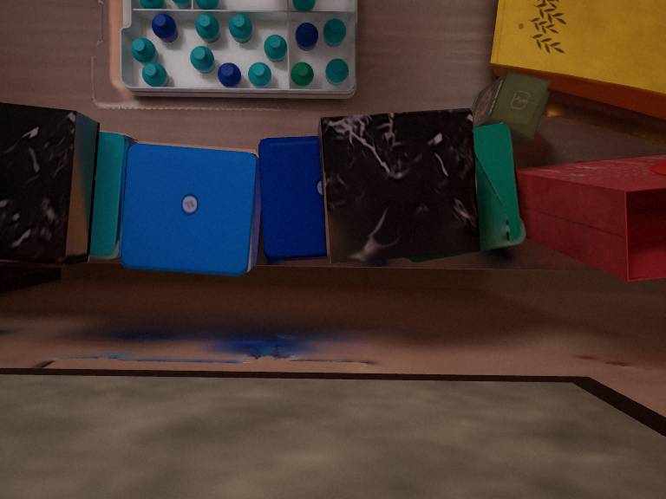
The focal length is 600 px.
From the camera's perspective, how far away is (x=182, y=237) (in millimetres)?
570

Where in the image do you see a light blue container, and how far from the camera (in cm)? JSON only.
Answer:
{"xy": [214, 234], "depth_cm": 57.1}

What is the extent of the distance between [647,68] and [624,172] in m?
0.135

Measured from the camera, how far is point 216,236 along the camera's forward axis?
0.572 m

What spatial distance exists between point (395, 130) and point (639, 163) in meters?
0.301

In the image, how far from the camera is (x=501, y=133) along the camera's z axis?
584mm

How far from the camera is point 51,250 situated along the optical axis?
503mm

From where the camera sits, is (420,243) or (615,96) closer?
(420,243)

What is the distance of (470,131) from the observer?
1.714 ft

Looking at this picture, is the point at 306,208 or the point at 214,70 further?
the point at 214,70

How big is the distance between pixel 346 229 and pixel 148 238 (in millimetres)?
192

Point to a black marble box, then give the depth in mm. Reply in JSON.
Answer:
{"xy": [423, 187], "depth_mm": 522}

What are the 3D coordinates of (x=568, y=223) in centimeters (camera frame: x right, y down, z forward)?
(21.3, -2.3, 54.4)

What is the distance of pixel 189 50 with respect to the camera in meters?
0.675

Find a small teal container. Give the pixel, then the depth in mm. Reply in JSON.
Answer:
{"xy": [238, 24], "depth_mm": 637}

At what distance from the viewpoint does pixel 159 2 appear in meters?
0.644

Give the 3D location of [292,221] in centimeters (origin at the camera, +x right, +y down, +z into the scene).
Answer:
(-3.9, -2.7, 57.6)

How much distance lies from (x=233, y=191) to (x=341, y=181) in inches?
4.53

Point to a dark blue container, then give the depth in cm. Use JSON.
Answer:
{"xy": [284, 173], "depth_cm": 57.3}

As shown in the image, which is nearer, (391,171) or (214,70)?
(391,171)

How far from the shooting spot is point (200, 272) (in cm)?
57.2
